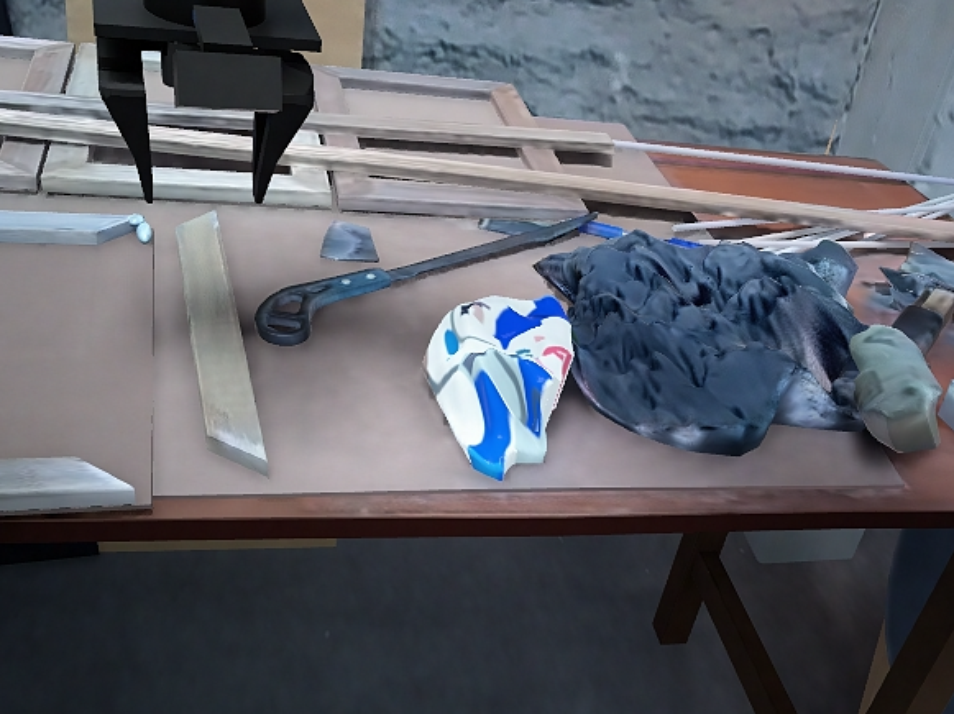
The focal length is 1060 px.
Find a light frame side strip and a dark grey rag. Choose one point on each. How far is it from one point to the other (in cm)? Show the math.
Light frame side strip: at (224, 337), depth ≈ 64.6 cm
Dark grey rag: at (784, 332), depth ≈ 71.4 cm
Gap in the image plane ≈ 35.8 cm
Depth gap = 71.4 − 64.6 = 6.8 cm
Distance = √(gap in the image plane² + depth gap²) = √(35.8² + 6.8²) = 36.4 cm
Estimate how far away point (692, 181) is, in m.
1.061
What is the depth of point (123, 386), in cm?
60.2
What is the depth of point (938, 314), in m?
0.827
